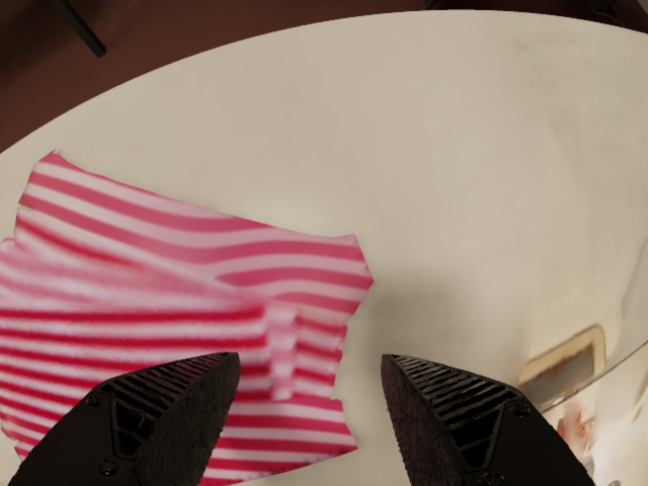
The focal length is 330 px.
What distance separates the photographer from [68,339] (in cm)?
14.0

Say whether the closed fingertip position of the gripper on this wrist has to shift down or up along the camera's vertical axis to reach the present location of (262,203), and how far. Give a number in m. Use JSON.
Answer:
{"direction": "up", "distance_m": 0.062}

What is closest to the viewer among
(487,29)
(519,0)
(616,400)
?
(616,400)

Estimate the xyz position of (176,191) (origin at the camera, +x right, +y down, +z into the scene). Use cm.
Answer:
(-7.3, -2.5, 15.3)

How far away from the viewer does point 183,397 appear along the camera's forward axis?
0.225 feet

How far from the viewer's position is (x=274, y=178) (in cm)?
15.3

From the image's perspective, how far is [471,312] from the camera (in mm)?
143

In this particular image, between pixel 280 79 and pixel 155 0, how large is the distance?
1.522 meters

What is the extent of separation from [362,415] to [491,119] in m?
0.165

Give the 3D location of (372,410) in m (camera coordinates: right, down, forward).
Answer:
(0.022, 0.076, 0.137)

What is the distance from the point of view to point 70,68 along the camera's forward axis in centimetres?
102.0

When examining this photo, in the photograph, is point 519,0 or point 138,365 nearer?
point 138,365

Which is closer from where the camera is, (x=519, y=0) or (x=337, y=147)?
(x=337, y=147)

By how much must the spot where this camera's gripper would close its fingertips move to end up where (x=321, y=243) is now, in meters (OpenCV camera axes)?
(0.004, -0.043, 0.031)

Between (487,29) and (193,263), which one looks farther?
(487,29)

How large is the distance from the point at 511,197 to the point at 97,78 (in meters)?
1.461

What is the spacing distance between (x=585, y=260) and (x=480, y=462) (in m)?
0.152

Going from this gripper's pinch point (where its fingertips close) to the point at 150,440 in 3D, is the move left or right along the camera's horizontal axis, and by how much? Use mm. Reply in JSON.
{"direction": "left", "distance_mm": 29}

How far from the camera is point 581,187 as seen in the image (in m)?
0.153

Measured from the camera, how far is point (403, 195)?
15.2 cm

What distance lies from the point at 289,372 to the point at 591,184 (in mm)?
200

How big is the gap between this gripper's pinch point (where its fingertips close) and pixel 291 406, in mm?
37

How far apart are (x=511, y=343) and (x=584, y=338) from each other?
0.173ft

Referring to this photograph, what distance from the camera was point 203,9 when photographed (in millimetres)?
1042

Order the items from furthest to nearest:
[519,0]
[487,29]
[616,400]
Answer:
[519,0] → [487,29] → [616,400]

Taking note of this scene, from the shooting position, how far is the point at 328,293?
5.69 inches

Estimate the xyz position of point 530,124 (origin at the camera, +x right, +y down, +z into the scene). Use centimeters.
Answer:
(11.9, -6.9, 15.8)
